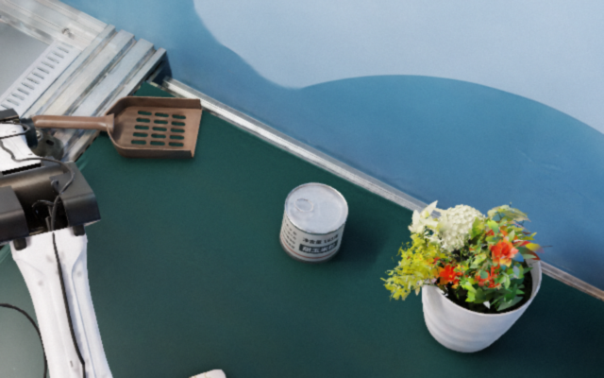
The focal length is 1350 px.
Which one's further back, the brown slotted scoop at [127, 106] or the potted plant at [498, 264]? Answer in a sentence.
Comparing the brown slotted scoop at [127, 106] with the potted plant at [498, 264], the object at greater depth is the brown slotted scoop.
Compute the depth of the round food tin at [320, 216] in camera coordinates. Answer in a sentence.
The round food tin at [320, 216] has a depth from the camera of 157 centimeters.
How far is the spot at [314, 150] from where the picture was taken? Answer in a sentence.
Seen from the camera, the spot at [314, 150] lies at a depth of 177 centimeters.
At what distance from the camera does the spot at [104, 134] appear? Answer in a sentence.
Measured from the camera, the spot at [104, 134] is 169 centimeters away.
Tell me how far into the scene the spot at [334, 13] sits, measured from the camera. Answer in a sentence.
The estimated depth of the spot at [334, 13] from the camera is 159 centimeters.
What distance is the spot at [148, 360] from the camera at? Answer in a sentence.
Seen from the camera, the spot at [148, 360] lies at a depth of 149 centimeters.
